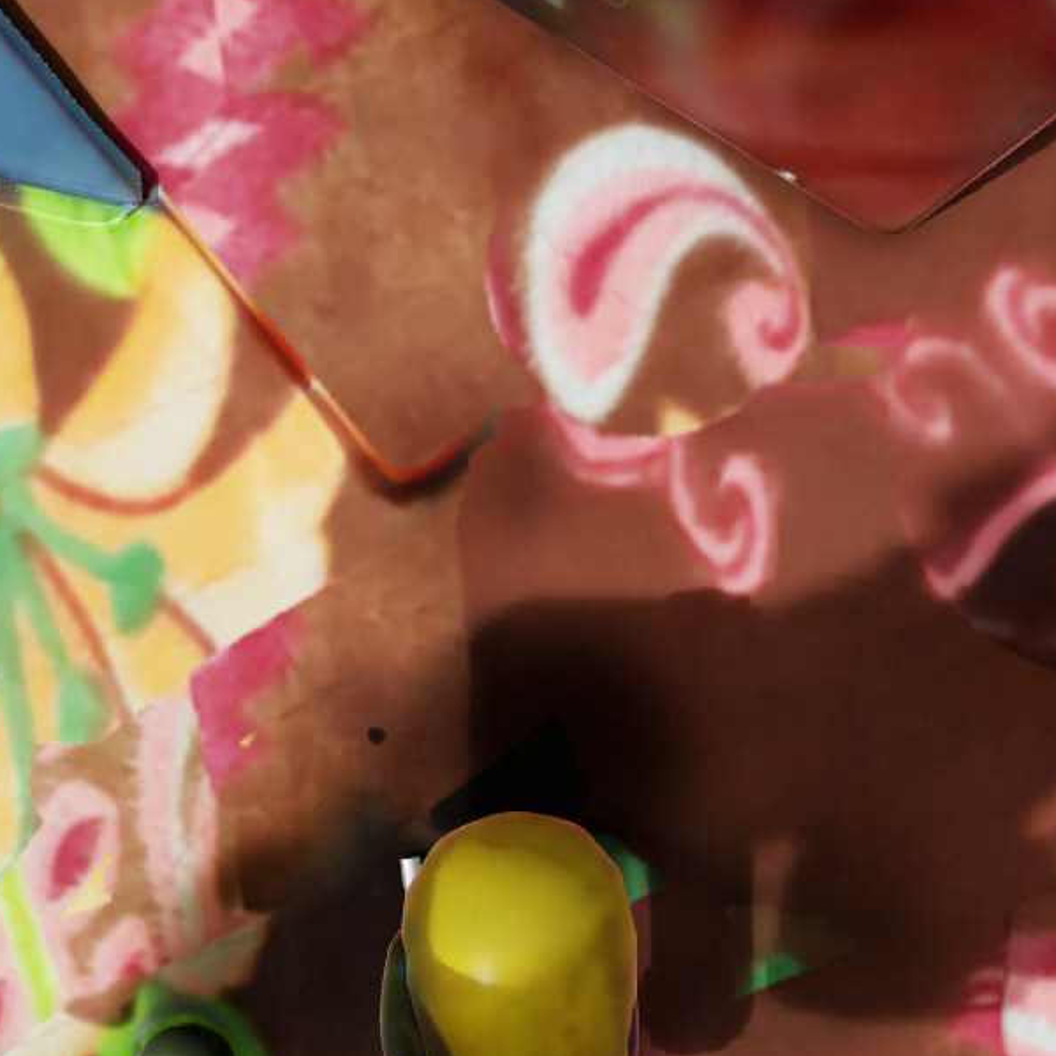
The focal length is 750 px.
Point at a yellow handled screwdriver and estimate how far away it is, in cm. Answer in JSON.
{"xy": [535, 1034], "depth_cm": 9.6}
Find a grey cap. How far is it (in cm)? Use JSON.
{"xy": [171, 1049], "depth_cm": 20.0}
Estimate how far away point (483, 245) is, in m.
0.192
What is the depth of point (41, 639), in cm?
19.9
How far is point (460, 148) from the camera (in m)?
0.190
